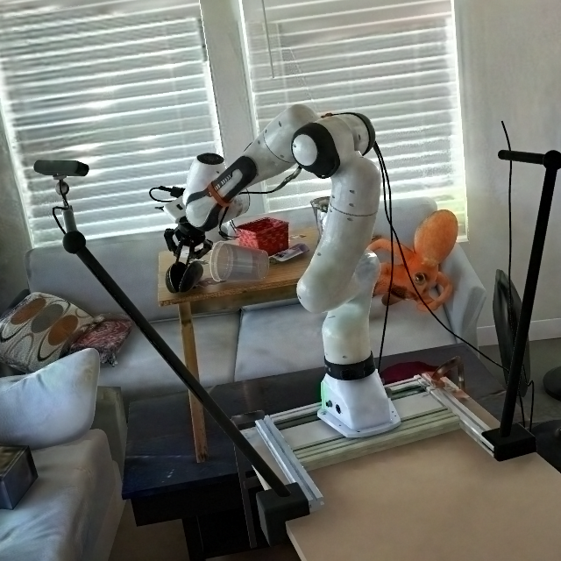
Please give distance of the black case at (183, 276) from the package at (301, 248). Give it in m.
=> 0.40 m.
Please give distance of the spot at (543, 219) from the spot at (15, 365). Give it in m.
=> 2.15 m.
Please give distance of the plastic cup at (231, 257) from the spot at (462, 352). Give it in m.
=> 1.08 m.
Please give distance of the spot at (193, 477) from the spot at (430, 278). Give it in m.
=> 1.35 m.
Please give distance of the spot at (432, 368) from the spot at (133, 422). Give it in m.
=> 1.03 m.
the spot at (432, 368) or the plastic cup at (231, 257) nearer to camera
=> The plastic cup at (231, 257).
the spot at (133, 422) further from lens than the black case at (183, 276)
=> Yep.
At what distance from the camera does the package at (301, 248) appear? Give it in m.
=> 2.68 m.
